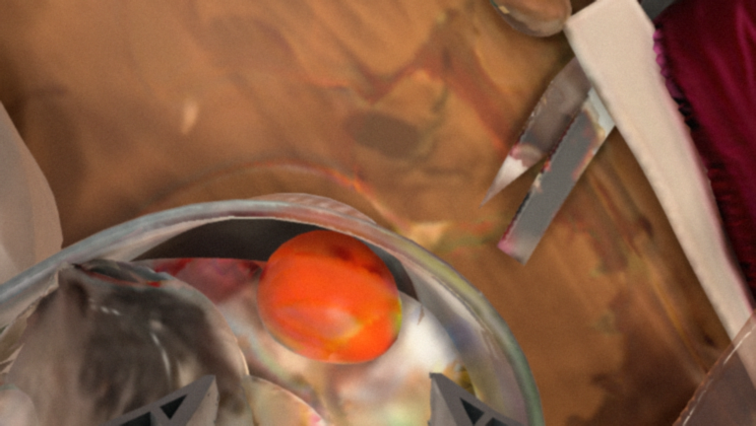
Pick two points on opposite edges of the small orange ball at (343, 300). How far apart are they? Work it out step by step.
Real size: about 3.1 cm
Opposite edges: (259, 279), (402, 315)
Size in pixels = sqrt((402 - 259)^2 + (315 - 279)^2) = 147 px
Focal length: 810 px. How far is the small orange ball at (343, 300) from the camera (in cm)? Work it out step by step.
Depth = focal length * real size / size in pixels = 810 * 3.1 / 147 = 17.1 cm
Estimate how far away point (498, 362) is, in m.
0.160
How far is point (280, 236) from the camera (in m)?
0.233
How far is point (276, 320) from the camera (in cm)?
16.3
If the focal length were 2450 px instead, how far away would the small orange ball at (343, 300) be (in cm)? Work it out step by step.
Depth = focal length * real size / size in pixels = 2450 * 3.1 / 147 = 51.7 cm
